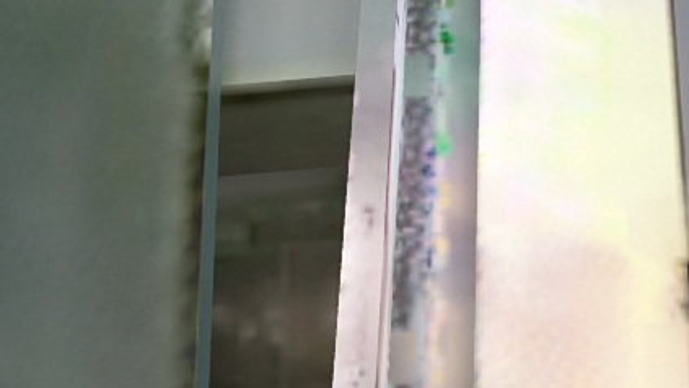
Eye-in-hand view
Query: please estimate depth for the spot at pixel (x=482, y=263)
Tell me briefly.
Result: Its depth is about 0.110 m.
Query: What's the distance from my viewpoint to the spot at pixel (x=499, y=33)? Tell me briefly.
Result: Approximately 0.124 m.
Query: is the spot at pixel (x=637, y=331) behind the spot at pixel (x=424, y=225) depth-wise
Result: no
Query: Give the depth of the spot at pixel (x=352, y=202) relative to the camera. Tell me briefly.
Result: It's about 0.119 m away.
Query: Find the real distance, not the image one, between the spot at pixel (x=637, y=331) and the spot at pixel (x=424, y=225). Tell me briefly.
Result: My estimate is 0.032 m.
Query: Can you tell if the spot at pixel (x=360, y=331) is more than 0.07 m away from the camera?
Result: yes
